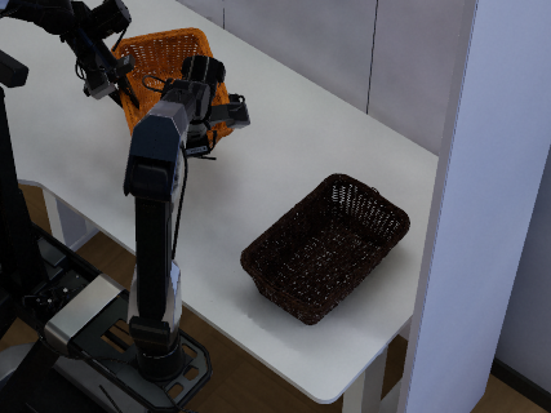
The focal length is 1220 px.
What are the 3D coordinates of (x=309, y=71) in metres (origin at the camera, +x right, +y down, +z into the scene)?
(0.072, -0.291, 2.645)

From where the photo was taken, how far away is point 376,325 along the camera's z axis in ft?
7.389

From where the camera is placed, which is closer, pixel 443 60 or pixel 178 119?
pixel 178 119

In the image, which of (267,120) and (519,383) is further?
(519,383)

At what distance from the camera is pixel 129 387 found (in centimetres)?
216.9

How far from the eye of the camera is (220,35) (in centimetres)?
273.7

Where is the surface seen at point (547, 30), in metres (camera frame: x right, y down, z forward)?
(0.417, -0.270, 1.879)

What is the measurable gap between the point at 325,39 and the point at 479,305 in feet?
2.060

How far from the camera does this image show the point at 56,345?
2260 millimetres

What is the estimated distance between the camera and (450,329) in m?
2.345

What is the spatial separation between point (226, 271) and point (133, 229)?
0.691 ft

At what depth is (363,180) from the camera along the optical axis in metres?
2.473

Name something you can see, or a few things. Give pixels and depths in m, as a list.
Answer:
- dark brown basket (285, 230): 2.298 m

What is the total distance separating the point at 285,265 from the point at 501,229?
40.8 centimetres

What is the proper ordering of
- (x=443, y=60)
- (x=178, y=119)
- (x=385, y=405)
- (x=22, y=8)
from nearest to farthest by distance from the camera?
(x=178, y=119), (x=22, y=8), (x=443, y=60), (x=385, y=405)

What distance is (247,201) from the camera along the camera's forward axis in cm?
243.5

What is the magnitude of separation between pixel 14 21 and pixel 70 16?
0.614 meters

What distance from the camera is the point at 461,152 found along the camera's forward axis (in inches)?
71.94
